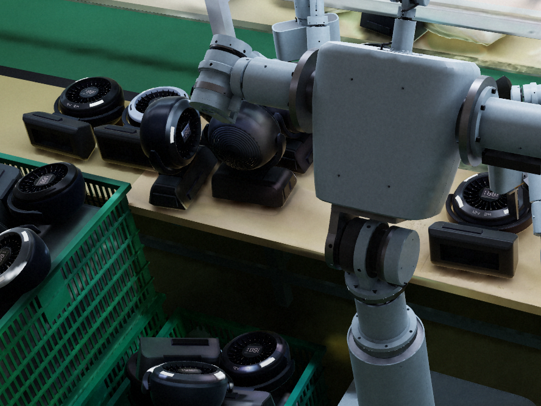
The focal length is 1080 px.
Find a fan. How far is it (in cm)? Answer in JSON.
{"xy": [97, 98], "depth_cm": 306.6}
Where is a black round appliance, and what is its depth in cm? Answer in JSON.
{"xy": [259, 144], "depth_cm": 262.5}
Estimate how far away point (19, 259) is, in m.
2.494
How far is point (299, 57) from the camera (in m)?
2.565
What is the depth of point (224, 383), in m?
2.540
